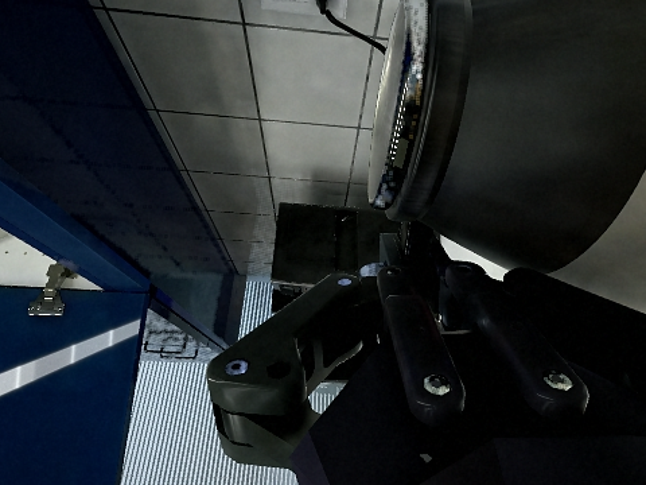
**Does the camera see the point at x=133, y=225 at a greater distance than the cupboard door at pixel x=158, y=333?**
nope

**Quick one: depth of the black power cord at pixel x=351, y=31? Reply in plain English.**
I'd say 49.2 cm.

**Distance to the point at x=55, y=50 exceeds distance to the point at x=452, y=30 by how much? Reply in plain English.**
I'd say 39.8 cm.

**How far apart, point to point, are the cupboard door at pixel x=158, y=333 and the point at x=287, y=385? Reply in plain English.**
I'd say 94.2 cm.

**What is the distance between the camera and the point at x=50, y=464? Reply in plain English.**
Roughly 61.1 cm from the viewpoint.

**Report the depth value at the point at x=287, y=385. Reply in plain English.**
Maybe 8.3 cm.

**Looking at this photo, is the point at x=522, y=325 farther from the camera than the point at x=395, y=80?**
nope

